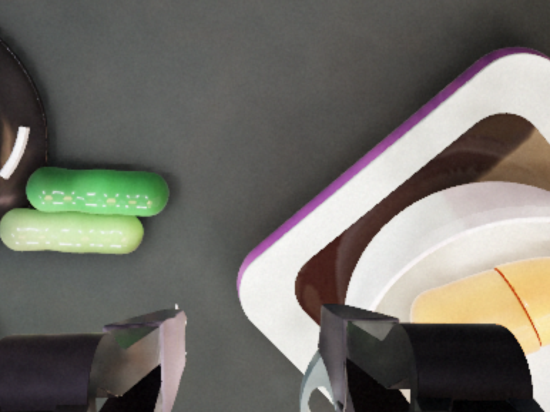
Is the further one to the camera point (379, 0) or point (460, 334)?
point (379, 0)

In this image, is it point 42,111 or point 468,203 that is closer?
point 468,203

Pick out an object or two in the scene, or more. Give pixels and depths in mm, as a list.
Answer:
- green toy vegetable (150,186): 305 mm

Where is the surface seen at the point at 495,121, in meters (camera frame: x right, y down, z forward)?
(0.082, -0.031, 0.273)

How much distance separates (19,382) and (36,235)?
0.645ft

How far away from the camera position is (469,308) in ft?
0.859

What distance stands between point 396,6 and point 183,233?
13.3 centimetres

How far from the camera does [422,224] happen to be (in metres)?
0.253

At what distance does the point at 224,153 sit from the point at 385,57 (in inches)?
3.08

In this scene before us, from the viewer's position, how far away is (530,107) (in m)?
0.271

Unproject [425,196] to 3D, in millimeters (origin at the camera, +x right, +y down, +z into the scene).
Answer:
(58, -4, 282)

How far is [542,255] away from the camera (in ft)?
0.938

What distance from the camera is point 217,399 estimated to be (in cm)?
35.0

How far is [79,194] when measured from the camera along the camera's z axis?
0.984ft

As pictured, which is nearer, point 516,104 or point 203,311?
point 516,104

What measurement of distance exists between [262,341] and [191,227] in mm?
64

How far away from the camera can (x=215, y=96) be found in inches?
11.99

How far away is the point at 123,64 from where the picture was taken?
11.83 inches
